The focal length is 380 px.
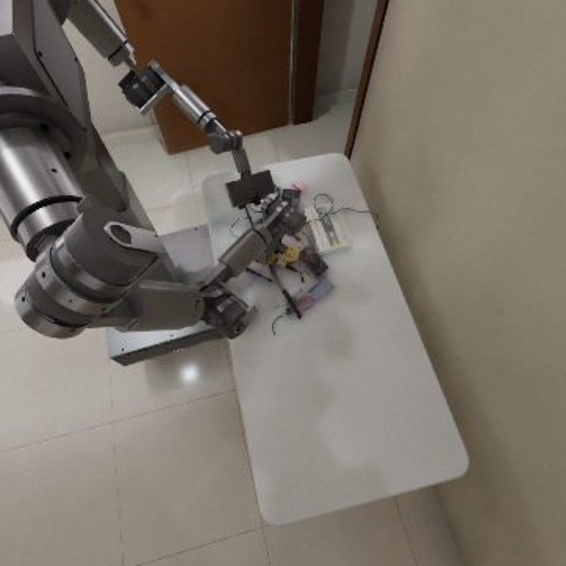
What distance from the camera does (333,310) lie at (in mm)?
1271

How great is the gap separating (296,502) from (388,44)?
4.592ft

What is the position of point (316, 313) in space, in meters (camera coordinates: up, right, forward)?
(-0.091, 0.106, 1.266)

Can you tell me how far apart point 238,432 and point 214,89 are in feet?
6.169

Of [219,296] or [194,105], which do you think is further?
[194,105]

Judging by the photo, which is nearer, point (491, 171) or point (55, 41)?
point (55, 41)

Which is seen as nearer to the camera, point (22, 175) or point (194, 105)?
point (22, 175)

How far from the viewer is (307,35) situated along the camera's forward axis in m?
2.051

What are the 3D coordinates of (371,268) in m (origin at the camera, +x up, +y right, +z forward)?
(0.063, 0.305, 1.338)

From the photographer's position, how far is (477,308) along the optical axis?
1.082m

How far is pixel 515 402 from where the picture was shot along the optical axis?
1.023 metres

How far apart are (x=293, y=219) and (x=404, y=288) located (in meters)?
0.723

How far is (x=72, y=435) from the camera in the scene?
1784mm

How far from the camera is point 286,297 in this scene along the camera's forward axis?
1.274 m

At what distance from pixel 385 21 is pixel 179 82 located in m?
1.290

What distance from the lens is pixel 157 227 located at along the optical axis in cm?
225.6

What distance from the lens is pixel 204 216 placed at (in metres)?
2.293
